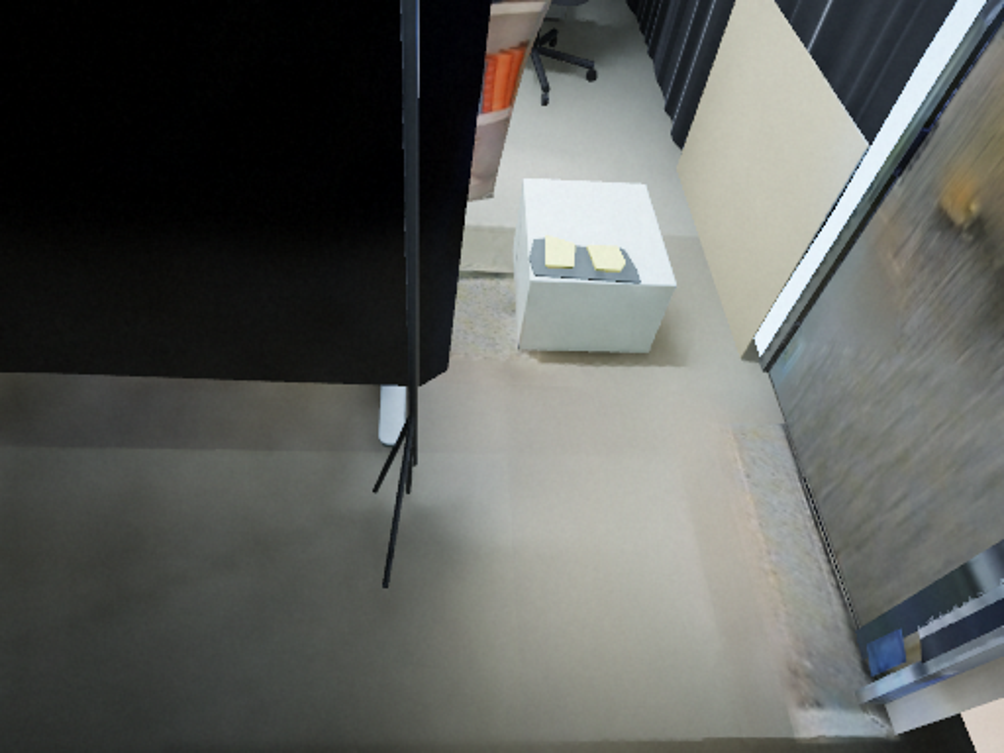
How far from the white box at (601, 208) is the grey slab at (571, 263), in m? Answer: 0.32 meters
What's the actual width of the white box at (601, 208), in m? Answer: 0.53 meters
